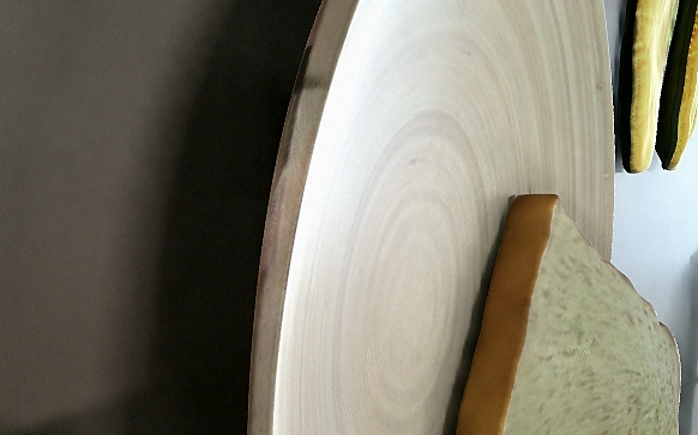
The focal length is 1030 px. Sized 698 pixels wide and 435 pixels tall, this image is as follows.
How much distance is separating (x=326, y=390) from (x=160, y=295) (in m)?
0.063

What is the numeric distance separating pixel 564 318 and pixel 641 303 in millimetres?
65

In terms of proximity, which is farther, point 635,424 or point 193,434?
point 635,424

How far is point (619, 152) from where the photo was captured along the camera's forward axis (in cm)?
70.1

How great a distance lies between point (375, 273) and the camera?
1.027 ft

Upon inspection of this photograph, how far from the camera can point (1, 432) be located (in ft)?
0.653

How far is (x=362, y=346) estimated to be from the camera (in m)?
0.308

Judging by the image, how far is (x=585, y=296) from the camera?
1.360 feet

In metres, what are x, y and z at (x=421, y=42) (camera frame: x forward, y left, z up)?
(0.311, -0.022, 0.053)

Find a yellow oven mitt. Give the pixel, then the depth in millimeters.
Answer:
[642,40], 656 millimeters

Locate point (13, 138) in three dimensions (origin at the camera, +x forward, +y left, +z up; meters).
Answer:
(0.195, 0.064, 0.015)

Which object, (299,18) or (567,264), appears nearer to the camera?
(299,18)

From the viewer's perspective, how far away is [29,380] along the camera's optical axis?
0.205 m

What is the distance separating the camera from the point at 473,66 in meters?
0.356

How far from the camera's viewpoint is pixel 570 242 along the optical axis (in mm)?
405

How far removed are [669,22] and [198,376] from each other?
1.891 ft

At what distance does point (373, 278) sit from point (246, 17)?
3.57 inches

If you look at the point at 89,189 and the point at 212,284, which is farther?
the point at 212,284
